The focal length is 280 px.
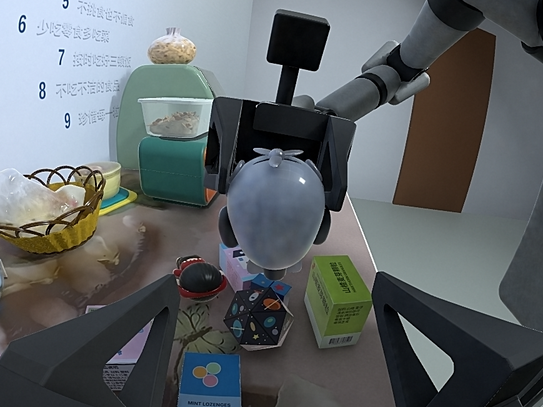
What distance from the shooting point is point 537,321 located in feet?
0.593

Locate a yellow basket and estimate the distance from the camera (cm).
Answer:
[76,236], 35.0 cm

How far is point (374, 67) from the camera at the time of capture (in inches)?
17.27

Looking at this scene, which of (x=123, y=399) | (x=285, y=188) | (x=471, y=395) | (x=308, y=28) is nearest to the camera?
(x=471, y=395)

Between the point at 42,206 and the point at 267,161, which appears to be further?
the point at 42,206

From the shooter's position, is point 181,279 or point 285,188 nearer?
point 285,188

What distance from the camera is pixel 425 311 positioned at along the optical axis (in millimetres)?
71

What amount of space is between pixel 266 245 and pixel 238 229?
15 millimetres

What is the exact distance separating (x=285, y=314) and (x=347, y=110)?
0.281 meters

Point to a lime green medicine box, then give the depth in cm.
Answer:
[333,312], 24.5 cm

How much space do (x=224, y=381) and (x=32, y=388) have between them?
203 millimetres

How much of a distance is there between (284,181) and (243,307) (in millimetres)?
168

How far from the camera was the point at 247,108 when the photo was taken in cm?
20.7

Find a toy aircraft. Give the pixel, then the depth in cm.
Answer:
(273, 234), 12.4 cm

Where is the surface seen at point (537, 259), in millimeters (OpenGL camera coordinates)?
(281, -63, -199)

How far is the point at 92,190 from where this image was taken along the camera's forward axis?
0.455 meters

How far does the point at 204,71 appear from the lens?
2.215ft

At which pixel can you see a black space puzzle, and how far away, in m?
(255, 308), 0.242 m

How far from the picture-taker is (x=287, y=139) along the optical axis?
0.218 m

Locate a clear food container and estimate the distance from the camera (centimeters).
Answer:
(188, 115), 49.3 centimeters

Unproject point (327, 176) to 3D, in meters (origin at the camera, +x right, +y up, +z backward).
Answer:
(0.039, 0.018, -0.192)

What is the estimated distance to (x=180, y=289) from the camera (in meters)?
0.294
